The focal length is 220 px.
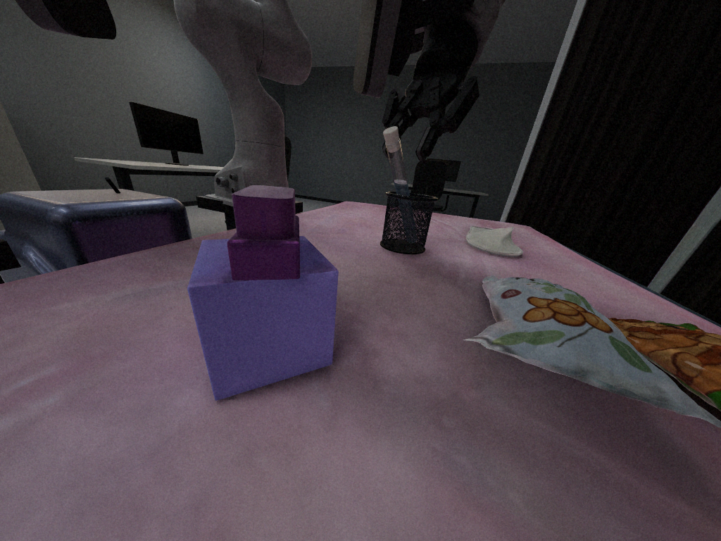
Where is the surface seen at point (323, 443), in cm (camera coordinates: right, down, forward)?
(-1.8, 8.4, 10.7)

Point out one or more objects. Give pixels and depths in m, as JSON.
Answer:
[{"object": "black pen holder", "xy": [393, 248], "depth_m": 0.396}, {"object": "white slipper", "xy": [488, 244], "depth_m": 0.450}, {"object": "block", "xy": [235, 334], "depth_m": 0.109}, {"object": "purple toy brick", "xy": [263, 244], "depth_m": 0.096}, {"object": "long cylinder", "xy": [393, 149], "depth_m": 0.300}]

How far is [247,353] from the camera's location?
11.6cm

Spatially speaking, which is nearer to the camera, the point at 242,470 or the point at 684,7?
the point at 242,470

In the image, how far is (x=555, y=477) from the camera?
10.3 centimetres

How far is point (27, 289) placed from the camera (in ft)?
0.633

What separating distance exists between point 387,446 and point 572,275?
42.6cm

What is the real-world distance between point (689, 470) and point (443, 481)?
0.428 feet

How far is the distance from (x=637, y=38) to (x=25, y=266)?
155.0cm

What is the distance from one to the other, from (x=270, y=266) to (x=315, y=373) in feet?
0.265

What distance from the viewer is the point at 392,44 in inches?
2.50

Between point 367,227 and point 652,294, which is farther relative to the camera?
point 367,227

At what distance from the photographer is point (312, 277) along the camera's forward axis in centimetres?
11.6

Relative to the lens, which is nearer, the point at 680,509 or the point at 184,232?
the point at 680,509

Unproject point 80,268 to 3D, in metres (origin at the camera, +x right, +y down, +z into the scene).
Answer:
(-0.296, -0.002, 0.233)

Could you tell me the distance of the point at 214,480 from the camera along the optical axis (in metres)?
0.091

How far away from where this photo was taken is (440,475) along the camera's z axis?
0.100 metres

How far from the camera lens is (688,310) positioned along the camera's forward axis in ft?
0.957
